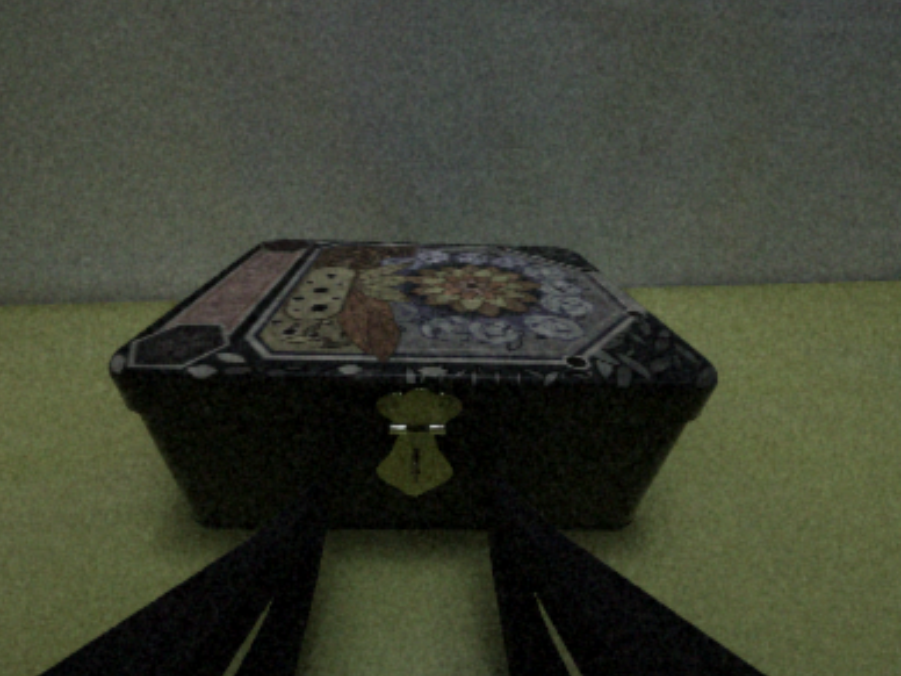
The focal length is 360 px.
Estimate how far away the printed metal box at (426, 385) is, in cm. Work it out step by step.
Real size ≈ 15.7 cm
Edge pixels: (114, 383), (717, 387)
Apparent size = √((717 - 114)² + (387 - 383)²) = 603 px
Distance from the camera = focal length · real size / apparent size = 360 · 15.7 / 603 = 9.4 cm
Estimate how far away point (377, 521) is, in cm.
12.7
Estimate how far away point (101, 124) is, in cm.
22.6
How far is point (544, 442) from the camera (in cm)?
10.6
